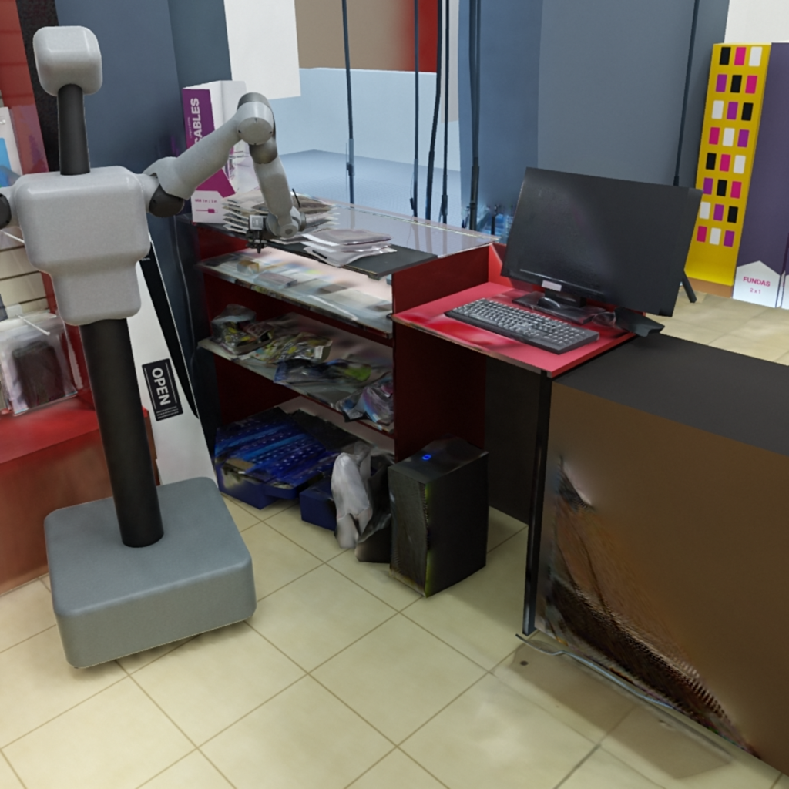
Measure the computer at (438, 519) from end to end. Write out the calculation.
Physical size ≈ 50.2 cm
Edges: (437, 438), (440, 591)
Size in pixels = √((440 − 437)² + (591 − 438)²) = 153 px
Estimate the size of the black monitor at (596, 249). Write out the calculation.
Physical size ≈ 42.2 cm
Edges: (580, 324), (613, 178)
Size in pixels = √((613 − 580)² + (324 − 178)²) = 150 px
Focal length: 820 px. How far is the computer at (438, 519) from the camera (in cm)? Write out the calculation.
Distance from the camera = focal length × physical size / size in pixels = 820 × 50.2 / 153 = 269.0 cm
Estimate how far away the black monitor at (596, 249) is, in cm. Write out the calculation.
Distance from the camera = focal length × physical size / size in pixels = 820 × 42.2 / 150 = 230.7 cm
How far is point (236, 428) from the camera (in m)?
3.433
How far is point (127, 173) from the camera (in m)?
2.096
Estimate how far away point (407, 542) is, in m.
2.650
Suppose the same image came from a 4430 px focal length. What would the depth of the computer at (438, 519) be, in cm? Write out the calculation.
Distance from the camera = focal length × physical size / size in pixels = 4430 × 50.2 / 153 = 1453.5 cm
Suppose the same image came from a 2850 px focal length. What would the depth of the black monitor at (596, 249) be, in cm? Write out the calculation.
Distance from the camera = focal length × physical size / size in pixels = 2850 × 42.2 / 150 = 801.8 cm
